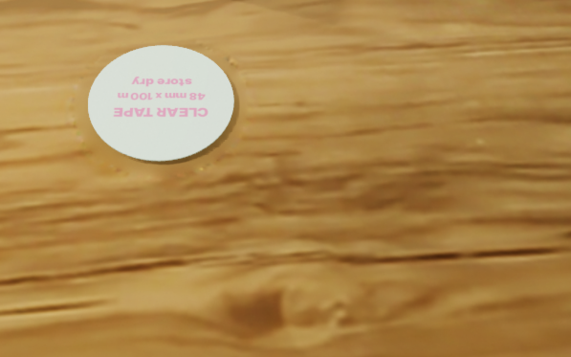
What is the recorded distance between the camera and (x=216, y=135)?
0.604m

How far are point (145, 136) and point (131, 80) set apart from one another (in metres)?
0.037

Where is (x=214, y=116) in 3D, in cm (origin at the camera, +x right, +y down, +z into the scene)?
(-3.7, -3.2, 61.1)

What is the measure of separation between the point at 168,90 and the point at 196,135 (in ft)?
0.108

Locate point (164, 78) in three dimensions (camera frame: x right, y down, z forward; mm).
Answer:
(-64, -53, 623)

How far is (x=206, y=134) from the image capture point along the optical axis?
0.604 m

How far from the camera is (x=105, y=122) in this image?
60.6 centimetres

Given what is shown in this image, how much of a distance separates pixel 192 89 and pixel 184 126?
25mm

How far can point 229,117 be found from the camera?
2.003 feet

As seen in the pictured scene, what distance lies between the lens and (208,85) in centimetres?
62.2

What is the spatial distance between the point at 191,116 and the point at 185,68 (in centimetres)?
3.2

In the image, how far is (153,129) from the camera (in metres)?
0.604

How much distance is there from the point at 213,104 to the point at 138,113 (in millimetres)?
39

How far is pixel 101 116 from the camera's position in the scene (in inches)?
23.94

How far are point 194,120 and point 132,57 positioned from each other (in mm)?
54

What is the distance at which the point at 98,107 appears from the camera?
611mm

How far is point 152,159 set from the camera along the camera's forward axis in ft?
1.949

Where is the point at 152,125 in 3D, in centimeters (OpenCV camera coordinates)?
(-6.8, -2.7, 60.6)
